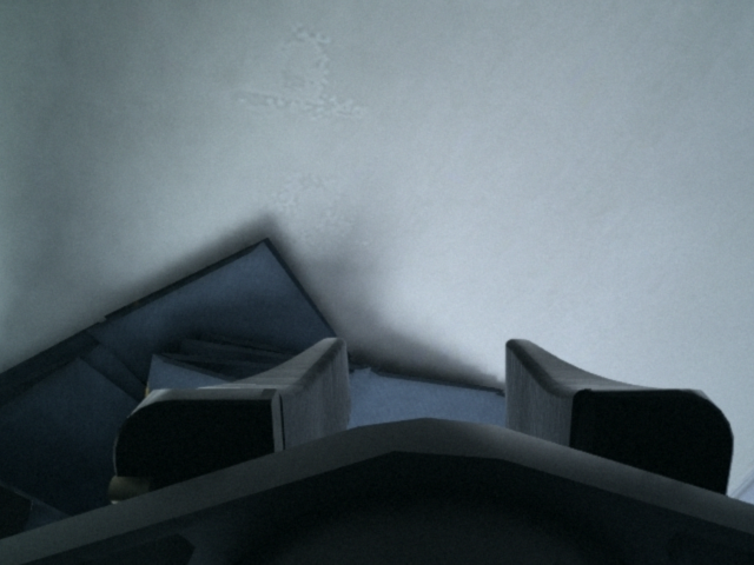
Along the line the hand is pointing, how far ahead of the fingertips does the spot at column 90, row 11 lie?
0.076 m.
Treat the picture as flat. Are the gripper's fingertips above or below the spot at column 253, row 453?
Above.
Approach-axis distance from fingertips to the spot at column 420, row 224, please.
0.128 m.
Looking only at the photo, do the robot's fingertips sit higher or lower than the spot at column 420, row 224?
Lower.
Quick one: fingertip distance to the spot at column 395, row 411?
0.173 m.
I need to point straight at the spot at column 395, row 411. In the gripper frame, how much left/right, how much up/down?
Left 0.015 m, then down 0.087 m.
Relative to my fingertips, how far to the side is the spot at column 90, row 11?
Left 0.113 m.
